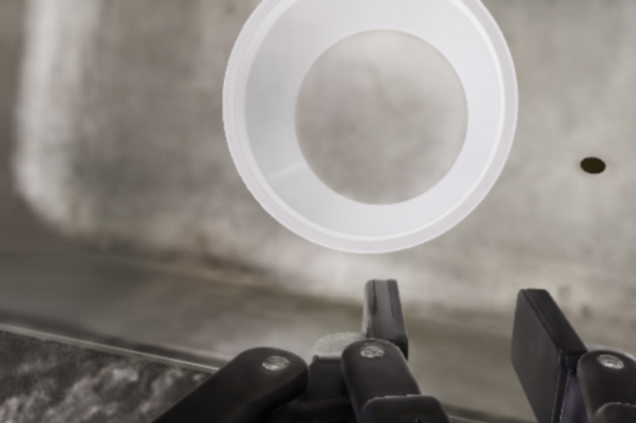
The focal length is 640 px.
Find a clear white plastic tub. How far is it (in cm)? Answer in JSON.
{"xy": [258, 145], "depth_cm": 28.0}
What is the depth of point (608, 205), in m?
0.318
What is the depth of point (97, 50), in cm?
33.3
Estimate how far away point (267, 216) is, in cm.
33.5
